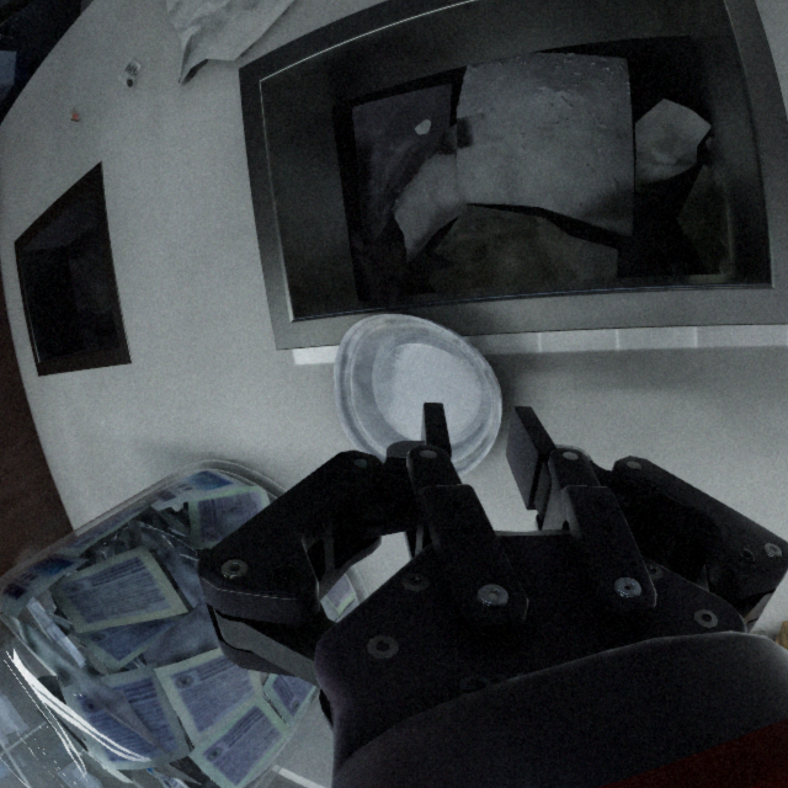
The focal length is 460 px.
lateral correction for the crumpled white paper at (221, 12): Left.
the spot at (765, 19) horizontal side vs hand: Right.
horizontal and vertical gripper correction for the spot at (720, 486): Right by 13 cm, down by 4 cm.
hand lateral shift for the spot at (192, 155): Left by 17 cm.
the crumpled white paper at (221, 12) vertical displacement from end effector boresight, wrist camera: Up by 23 cm.
